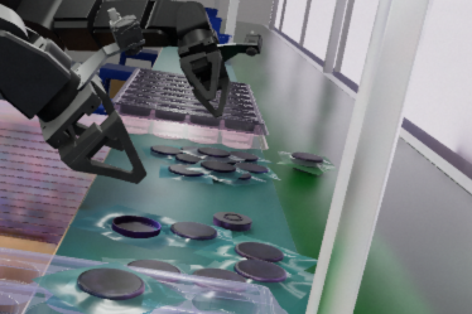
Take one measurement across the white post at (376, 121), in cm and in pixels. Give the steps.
Actual size ≈ 4.3 cm
Edges: (352, 115), (401, 127)
Size in the image = sqrt((401 - 352)^2 + (127 - 115)^2) = 50 px
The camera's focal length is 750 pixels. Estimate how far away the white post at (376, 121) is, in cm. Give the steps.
Depth = focal length * actual size / size in the image = 750 * 4.3 / 50 = 64.5 cm
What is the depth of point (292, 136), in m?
1.76
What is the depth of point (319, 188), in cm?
133.1
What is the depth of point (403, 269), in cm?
98.8
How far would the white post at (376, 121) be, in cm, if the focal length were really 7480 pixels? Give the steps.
Depth = focal length * actual size / size in the image = 7480 * 4.3 / 50 = 643.3 cm
